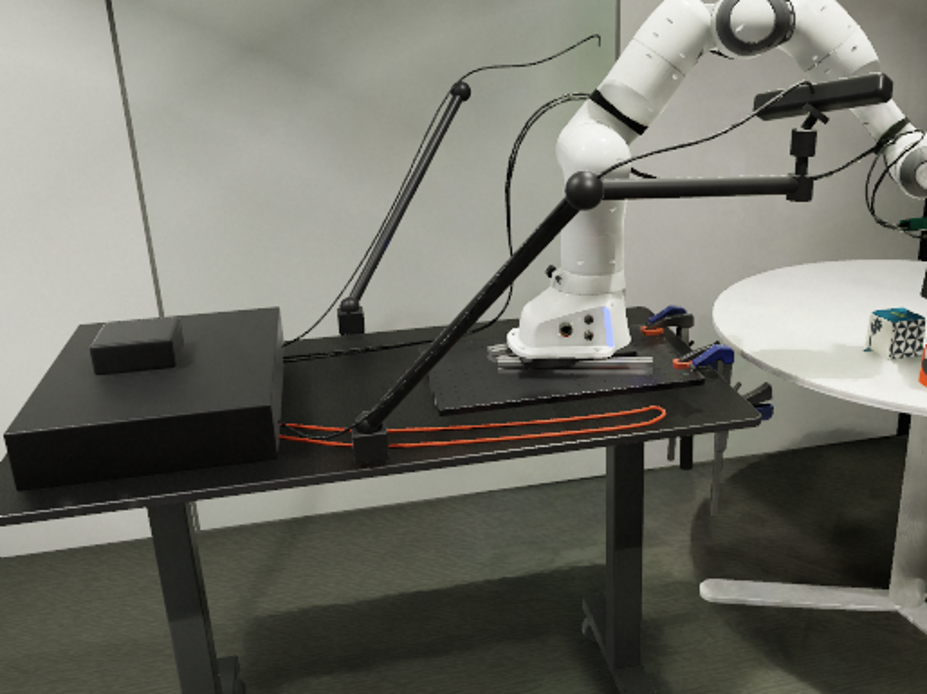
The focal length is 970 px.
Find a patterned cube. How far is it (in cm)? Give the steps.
Position in the image: (899, 337)
Edges: (892, 360), (899, 308)
Size in pixels = sqrt((899 - 892)^2 + (360 - 308)^2) = 52 px
Real size ≈ 10.8 cm
Depth = focal length * real size / size in pixels = 970 * 10.8 / 52 = 201.5 cm
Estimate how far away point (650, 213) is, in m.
2.732
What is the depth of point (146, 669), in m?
2.173
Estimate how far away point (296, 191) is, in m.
2.465
